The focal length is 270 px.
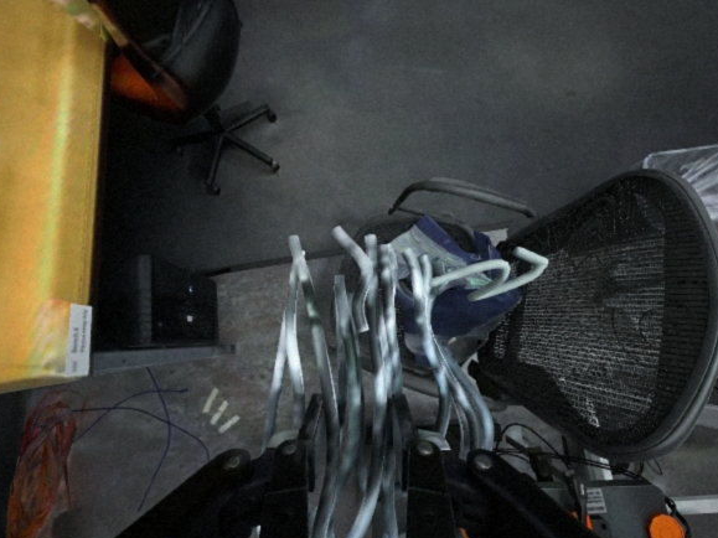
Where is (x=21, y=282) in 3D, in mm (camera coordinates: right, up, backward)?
(-755, -30, -600)

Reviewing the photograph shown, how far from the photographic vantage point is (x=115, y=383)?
1.247 m

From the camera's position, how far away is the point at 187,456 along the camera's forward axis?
3.828 feet

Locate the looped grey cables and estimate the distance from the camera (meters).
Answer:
(377, 490), 0.121 meters

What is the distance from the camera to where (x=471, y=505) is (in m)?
0.084

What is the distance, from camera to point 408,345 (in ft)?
2.618

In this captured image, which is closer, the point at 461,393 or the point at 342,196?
the point at 461,393

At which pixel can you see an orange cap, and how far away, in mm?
[656,527], 486 mm

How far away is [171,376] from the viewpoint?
4.121 ft

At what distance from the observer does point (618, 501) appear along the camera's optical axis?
1.655 ft

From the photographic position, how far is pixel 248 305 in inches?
52.95

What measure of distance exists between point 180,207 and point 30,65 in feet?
2.507

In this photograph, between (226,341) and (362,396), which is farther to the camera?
(226,341)

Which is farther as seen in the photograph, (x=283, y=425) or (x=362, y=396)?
(x=283, y=425)

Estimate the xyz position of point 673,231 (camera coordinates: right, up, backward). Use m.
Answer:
(0.539, 0.064, -0.458)

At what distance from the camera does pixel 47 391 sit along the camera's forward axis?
4.064 ft

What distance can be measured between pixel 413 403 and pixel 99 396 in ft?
4.809

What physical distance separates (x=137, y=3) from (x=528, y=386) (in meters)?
1.360

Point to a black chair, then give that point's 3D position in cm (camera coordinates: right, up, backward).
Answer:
(692, 285), at (52.9, -2.7, -42.2)

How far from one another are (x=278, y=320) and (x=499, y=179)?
4.718 feet
